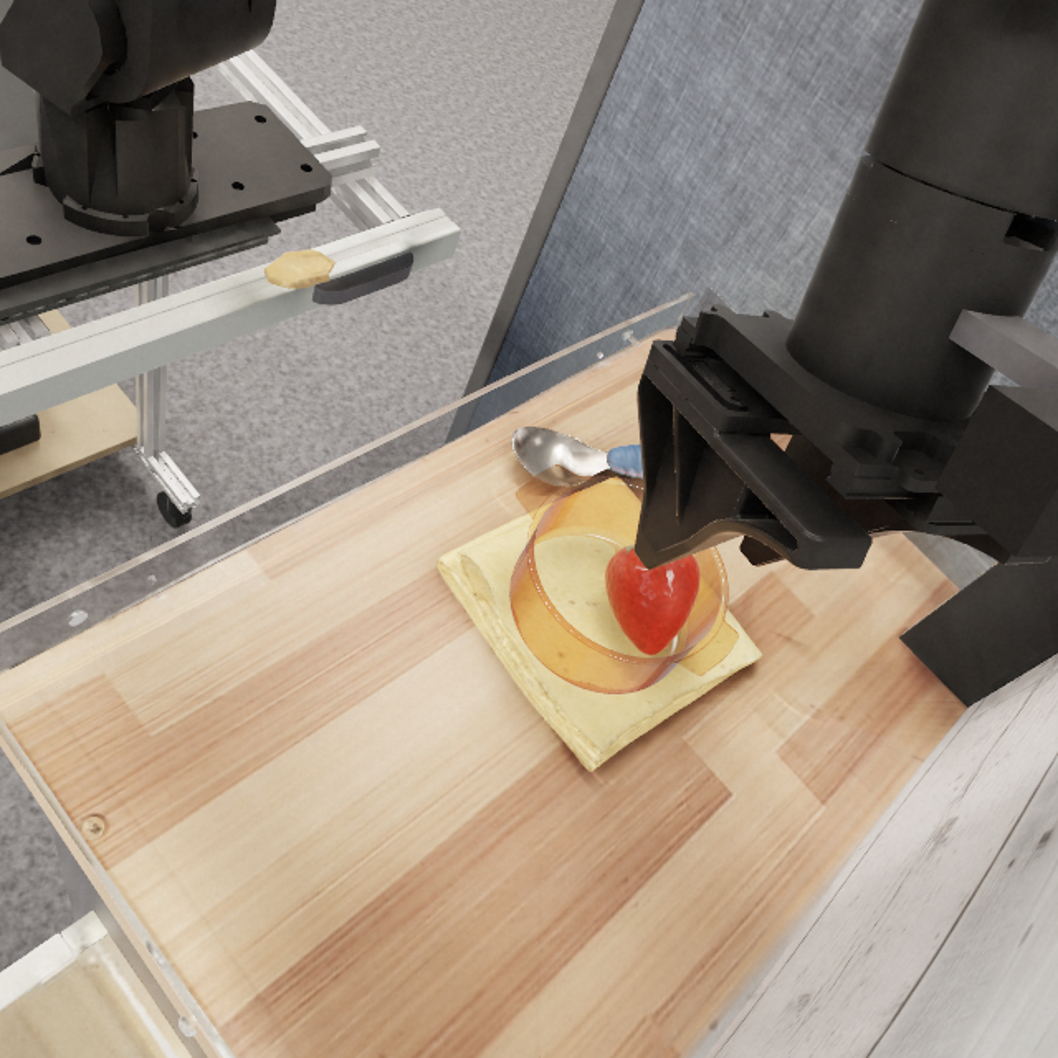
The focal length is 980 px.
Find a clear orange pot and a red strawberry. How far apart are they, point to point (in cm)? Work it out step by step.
Clear orange pot: pixel (582, 503), depth ≈ 42.1 cm
Red strawberry: pixel (632, 592), depth ≈ 39.7 cm
Gap in the image plane ≈ 4.2 cm
Depth gap = 42.1 - 39.7 = 2.4 cm
Straight-line distance = √(gap in the image plane² + depth gap²) = √(4.2² + 2.4²) = 4.8 cm
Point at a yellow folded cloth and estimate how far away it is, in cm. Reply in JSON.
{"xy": [589, 716], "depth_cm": 39.2}
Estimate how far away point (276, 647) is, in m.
0.375
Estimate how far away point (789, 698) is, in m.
0.442
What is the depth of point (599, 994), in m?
0.344
